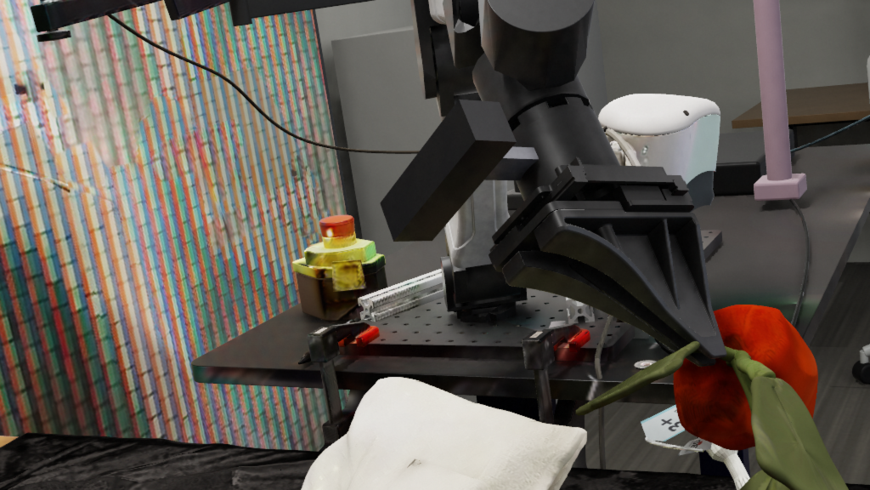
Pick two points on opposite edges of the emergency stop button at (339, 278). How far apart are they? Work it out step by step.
Real size ≈ 12.1 cm
Endpoints: (335, 215), (343, 320)
Size in pixels = √((343 − 335)² + (320 − 215)²) = 105 px
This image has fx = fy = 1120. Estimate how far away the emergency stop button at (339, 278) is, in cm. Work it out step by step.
Depth = focal length × real size / size in pixels = 1120 × 12.1 / 105 = 129.1 cm
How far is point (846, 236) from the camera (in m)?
1.34
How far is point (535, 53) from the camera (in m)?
0.58
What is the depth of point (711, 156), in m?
1.06
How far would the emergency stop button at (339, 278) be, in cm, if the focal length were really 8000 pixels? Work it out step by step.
Depth = focal length × real size / size in pixels = 8000 × 12.1 / 105 = 921.9 cm
